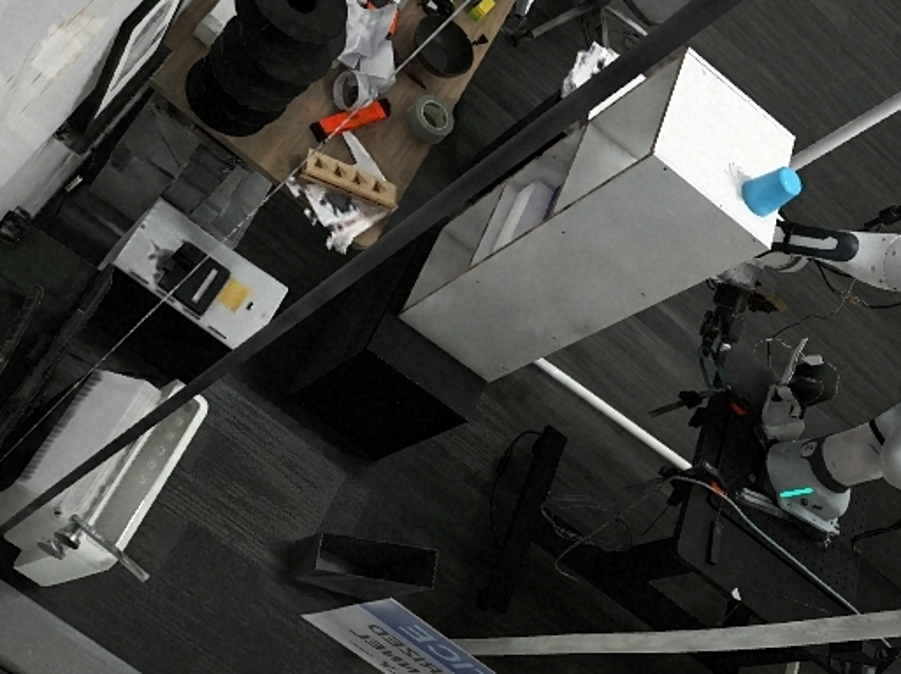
A ruler laid along the open-topped box at 376,576 would read about 0.4 m.
The actual distance between the white shelf cabinet at 692,222 and the filament spool at 267,88 is close to 0.9 m.
Of the open-topped box at 376,576 and the filament spool at 267,88, the lower depth value goes to the filament spool.
